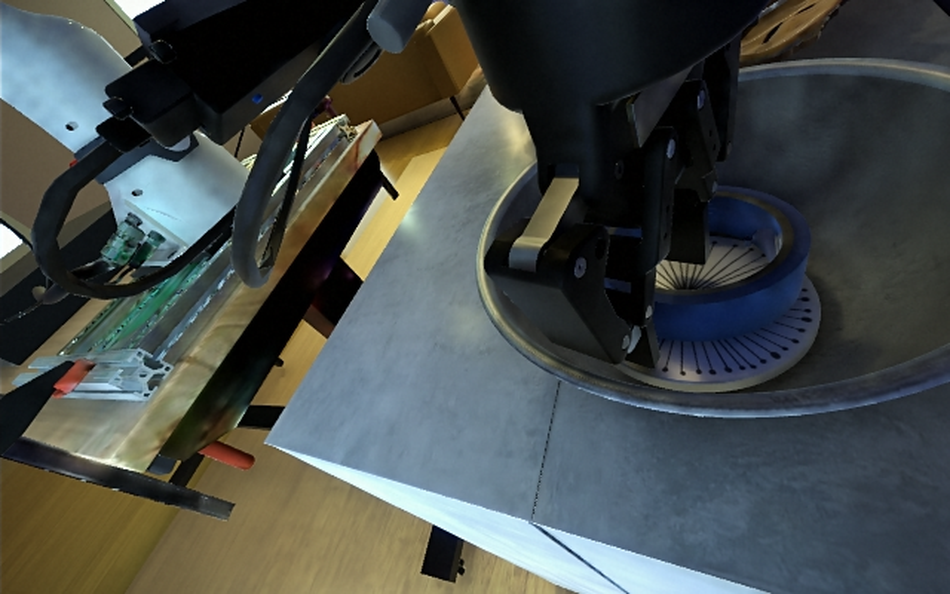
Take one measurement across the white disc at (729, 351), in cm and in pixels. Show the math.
True span ≈ 7.7 cm
Endpoints: (651, 384), (820, 313)
Span in the image = √((820 - 651)² + (384 - 313)²) = 183 px
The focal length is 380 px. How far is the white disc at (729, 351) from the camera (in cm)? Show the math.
Distance from the camera = focal length · true span / span in the image = 380 · 7.7 / 183 = 16.0 cm
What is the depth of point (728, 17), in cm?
7.6
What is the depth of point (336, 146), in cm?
61.9
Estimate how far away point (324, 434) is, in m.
0.269
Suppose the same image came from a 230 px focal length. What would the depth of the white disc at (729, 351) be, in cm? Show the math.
Distance from the camera = focal length · true span / span in the image = 230 · 7.7 / 183 = 9.7 cm
